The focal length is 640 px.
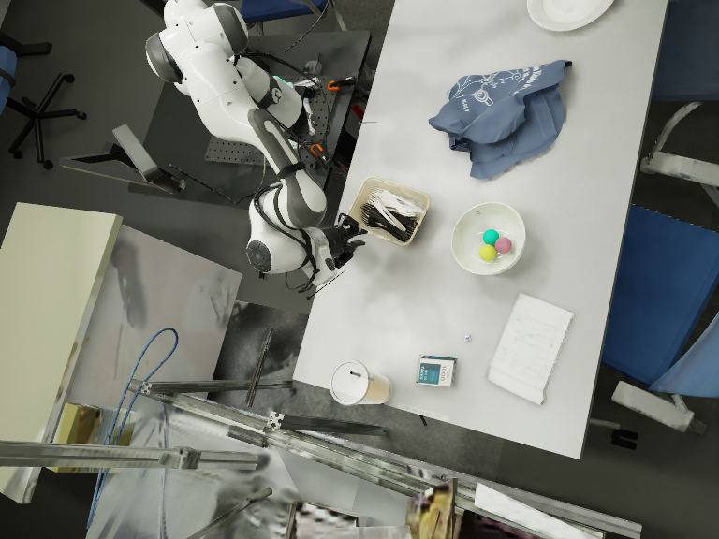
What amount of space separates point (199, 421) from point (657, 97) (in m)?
1.579

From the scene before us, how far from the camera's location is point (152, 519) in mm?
1856

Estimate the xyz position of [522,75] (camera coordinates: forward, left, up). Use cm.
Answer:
(162.7, -41.4, 49.3)

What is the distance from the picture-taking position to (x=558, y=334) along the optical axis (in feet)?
4.644

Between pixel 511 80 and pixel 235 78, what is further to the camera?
pixel 511 80

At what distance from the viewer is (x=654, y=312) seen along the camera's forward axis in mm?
1603

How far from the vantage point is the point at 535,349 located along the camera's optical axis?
56.37 inches

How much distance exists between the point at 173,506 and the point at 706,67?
189.6cm

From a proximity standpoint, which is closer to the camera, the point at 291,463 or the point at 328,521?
the point at 328,521

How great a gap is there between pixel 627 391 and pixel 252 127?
96.0 cm

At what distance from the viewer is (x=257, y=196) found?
1354 mm

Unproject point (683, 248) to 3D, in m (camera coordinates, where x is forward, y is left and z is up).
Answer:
(1.610, -0.814, 0.053)

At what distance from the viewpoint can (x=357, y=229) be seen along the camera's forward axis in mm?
1559

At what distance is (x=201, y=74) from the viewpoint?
49.60 inches

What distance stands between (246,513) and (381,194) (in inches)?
36.26

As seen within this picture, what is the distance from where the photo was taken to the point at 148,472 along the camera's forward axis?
1915 millimetres
